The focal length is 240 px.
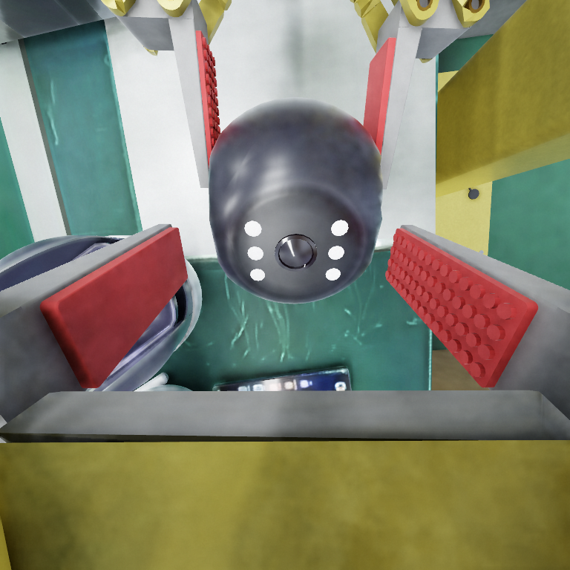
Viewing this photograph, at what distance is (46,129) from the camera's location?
0.853 feet

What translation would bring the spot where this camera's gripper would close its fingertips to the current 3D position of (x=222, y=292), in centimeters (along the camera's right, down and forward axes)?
(-7.4, 2.7, 17.7)

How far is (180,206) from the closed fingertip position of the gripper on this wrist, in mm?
206

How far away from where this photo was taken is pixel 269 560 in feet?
0.047

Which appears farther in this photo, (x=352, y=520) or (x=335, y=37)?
(x=335, y=37)

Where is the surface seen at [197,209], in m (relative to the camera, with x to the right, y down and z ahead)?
(-0.095, -0.082, 0.265)

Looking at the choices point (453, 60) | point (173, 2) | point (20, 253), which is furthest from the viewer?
point (453, 60)

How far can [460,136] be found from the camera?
0.337 meters

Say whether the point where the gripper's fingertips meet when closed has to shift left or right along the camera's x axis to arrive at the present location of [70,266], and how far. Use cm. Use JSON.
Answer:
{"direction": "left", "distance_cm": 4.9}

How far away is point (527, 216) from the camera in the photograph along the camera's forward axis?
3.115 ft

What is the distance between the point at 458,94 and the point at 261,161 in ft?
1.354

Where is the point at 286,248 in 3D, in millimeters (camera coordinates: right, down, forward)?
(1, -15, 101)

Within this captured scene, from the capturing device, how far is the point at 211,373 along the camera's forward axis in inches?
12.02

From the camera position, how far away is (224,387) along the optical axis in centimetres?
29.4

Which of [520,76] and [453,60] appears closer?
[520,76]

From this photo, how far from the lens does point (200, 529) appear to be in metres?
0.016

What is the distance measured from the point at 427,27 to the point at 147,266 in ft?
0.454

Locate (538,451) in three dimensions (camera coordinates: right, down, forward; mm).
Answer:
(21, 14, 20)

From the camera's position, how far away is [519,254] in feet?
3.207

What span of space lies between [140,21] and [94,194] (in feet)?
0.774

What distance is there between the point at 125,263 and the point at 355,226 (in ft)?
0.256

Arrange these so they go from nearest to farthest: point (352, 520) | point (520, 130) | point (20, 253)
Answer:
point (352, 520), point (20, 253), point (520, 130)

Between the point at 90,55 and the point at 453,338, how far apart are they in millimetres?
388

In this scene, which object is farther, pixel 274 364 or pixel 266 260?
pixel 274 364

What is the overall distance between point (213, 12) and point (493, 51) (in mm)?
344

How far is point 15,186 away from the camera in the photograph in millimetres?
273

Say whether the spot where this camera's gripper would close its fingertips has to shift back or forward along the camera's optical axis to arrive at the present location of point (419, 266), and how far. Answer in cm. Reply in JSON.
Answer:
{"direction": "back", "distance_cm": 3.2}
